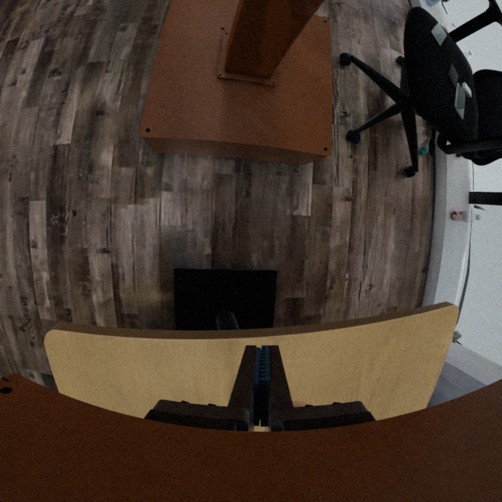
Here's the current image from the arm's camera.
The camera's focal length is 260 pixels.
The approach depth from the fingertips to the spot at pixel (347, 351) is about 162mm.
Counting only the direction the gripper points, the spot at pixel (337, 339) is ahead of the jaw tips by 153mm.
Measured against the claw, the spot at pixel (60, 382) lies left.
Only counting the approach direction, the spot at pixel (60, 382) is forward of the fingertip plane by 76mm.
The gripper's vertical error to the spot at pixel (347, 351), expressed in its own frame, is 61mm down.
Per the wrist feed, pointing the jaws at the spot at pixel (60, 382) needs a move down.
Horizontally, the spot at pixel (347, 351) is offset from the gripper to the right.
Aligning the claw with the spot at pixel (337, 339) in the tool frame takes 87mm to the right and 41mm down.
